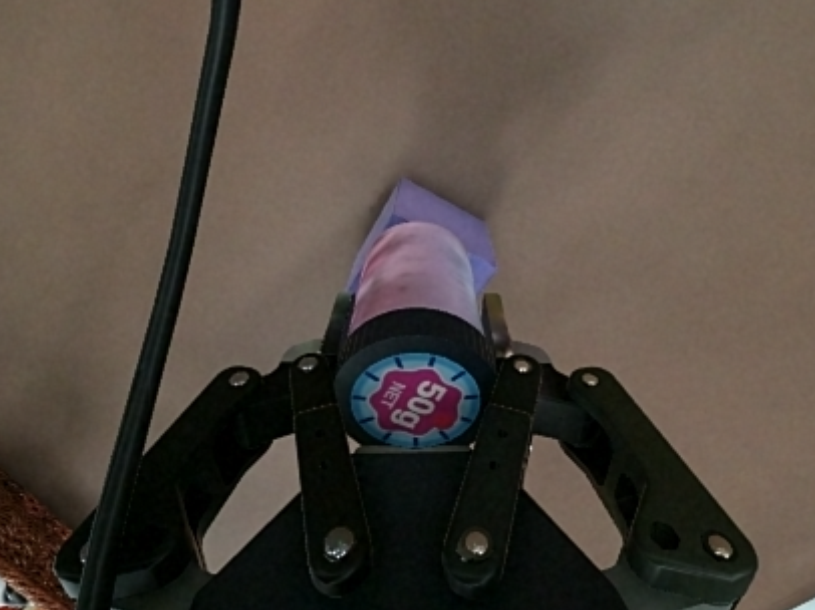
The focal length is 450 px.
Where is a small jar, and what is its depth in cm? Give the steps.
Location: (412, 271)
Opposite edges: (361, 279), (473, 277)
Size in pixels = √((473 − 361)² + (279 − 277)²) = 112 px
True size ≈ 4.3 cm
Depth = focal length × true size ÷ size in pixels = 450 × 4.3 ÷ 112 = 17.3 cm
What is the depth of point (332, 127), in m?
0.26
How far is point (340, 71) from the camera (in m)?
0.25
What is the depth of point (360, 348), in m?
0.13
